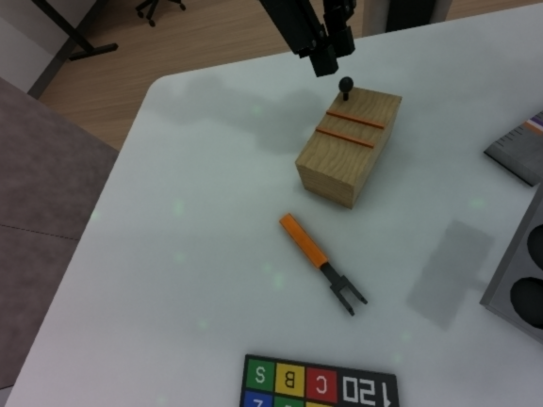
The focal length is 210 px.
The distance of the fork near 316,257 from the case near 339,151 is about 10cm.
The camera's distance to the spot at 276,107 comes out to 29cm.
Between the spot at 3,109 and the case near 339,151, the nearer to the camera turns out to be the case near 339,151.
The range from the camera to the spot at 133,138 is 36cm.
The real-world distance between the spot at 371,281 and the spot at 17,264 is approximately 92cm.
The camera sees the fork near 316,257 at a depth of 19cm.
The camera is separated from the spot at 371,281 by 18cm.
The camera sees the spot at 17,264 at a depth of 65cm.
